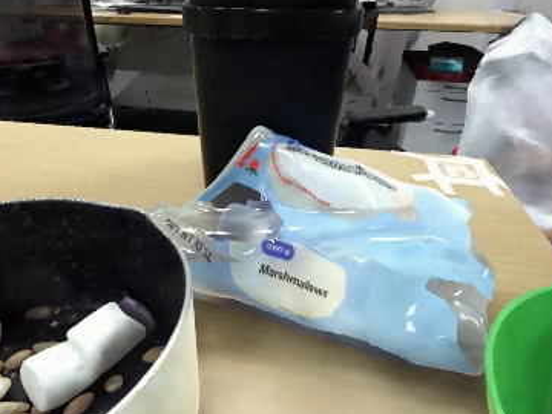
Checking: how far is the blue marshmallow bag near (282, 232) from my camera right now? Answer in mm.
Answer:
228 millimeters.
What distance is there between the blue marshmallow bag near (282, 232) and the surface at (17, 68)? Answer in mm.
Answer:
1545 millimeters.
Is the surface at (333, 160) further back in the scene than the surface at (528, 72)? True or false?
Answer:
False.
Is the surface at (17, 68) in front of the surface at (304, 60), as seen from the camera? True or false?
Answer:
False.
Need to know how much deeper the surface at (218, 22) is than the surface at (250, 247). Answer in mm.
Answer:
41 millimeters.
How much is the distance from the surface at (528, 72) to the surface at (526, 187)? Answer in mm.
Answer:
170 millimeters.
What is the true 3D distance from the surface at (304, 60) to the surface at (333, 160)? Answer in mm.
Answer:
71 millimeters.
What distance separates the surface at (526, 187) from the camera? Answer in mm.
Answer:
639 millimeters.
